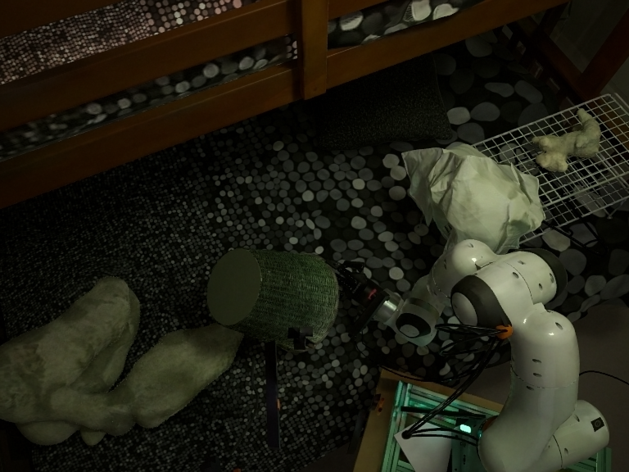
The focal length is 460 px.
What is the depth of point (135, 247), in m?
1.50
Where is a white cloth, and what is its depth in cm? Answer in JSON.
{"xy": [488, 190], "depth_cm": 110.2}
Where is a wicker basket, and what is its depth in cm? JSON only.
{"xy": [255, 282], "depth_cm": 108.8}
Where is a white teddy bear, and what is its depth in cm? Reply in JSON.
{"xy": [555, 151], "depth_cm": 115.9}
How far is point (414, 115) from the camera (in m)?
1.60
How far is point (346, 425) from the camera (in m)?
1.43
